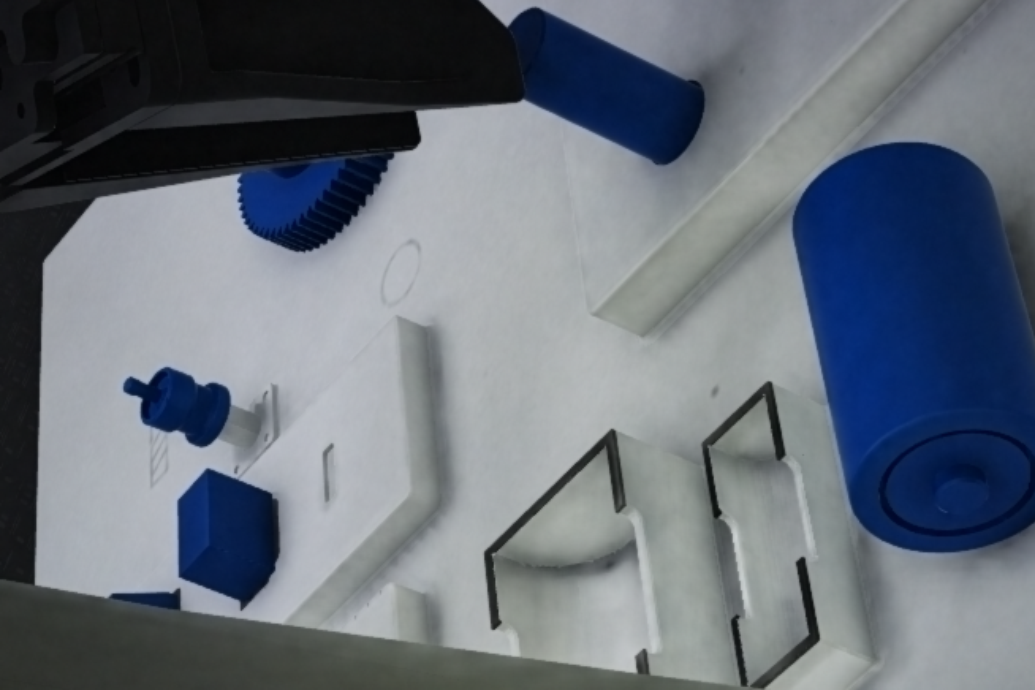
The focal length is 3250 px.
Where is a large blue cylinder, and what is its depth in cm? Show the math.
Pixel: (902, 317)
Endpoints: (867, 149), (977, 549)
Span in pixels = √((977 - 867)² + (549 - 149)²) = 415 px
Real span ≈ 6.5 cm
Distance = focal length × real span / span in pixels = 3250 × 6.5 / 415 = 50.9 cm
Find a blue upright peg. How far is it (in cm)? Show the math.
Pixel: (605, 102)
Endpoints: (579, 126), (618, 47)
Span in pixels = √((618 - 579)² + (126 - 47)²) = 88 px
Real span ≈ 1.6 cm
Distance = focal length × real span / span in pixels = 3250 × 1.6 / 88 = 59.1 cm
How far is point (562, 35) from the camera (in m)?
0.579
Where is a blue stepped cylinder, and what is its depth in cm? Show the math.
Pixel: (181, 398)
Endpoints: (123, 386), (226, 421)
Span in pixels = √((226 - 123)² + (421 - 386)²) = 109 px
Real span ≈ 2.4 cm
Distance = focal length × real span / span in pixels = 3250 × 2.4 / 109 = 71.6 cm
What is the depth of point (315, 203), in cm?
72.6
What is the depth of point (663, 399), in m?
0.593
